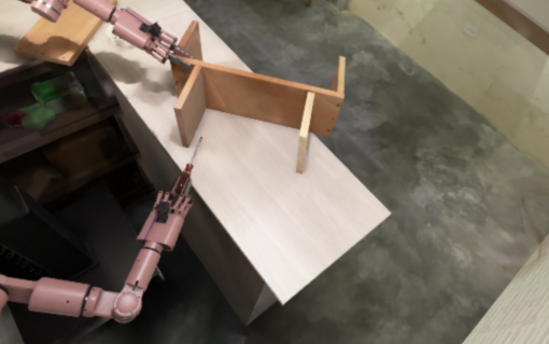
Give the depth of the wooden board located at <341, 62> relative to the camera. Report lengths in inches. 41.8 inches
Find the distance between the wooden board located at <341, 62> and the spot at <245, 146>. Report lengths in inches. 15.8 inches
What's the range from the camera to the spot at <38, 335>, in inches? 58.1 inches
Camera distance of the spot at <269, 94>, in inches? 40.3 inches
